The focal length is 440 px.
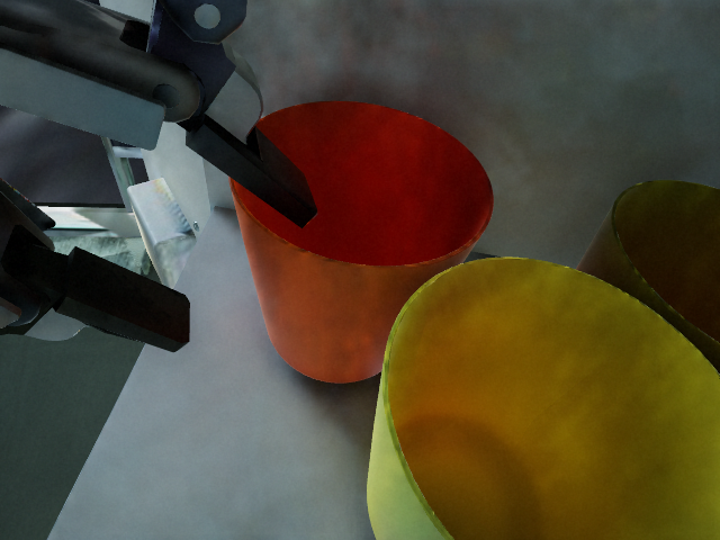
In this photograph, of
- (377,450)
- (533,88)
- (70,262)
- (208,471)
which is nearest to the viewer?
(377,450)

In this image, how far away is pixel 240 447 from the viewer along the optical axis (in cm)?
15.2

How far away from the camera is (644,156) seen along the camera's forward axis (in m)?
0.18

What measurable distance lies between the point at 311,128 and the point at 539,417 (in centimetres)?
12.4

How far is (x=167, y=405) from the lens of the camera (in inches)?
6.22

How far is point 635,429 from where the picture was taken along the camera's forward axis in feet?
0.37

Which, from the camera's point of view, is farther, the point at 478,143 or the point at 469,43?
the point at 478,143

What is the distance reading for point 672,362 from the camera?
0.342ft

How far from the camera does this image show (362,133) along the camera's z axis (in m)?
0.16

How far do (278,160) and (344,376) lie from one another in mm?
82

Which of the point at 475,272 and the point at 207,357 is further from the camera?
the point at 207,357

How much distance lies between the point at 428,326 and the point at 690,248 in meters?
0.12

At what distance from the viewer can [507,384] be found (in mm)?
144

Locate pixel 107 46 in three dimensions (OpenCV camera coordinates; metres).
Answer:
(-0.044, -0.039, 0.076)

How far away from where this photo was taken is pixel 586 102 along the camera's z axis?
6.61 inches

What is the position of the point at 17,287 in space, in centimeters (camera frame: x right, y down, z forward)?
(-8.2, 0.4, 10.5)

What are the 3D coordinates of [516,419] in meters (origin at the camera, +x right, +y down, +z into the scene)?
(0.054, 0.051, 0.149)

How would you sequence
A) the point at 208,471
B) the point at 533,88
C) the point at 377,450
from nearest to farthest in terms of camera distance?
the point at 377,450
the point at 208,471
the point at 533,88

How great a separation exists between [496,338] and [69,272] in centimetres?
12.2

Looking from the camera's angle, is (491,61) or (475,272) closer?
(475,272)

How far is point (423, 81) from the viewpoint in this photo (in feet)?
0.55

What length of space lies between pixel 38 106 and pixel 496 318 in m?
0.12

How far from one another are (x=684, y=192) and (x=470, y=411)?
0.346ft
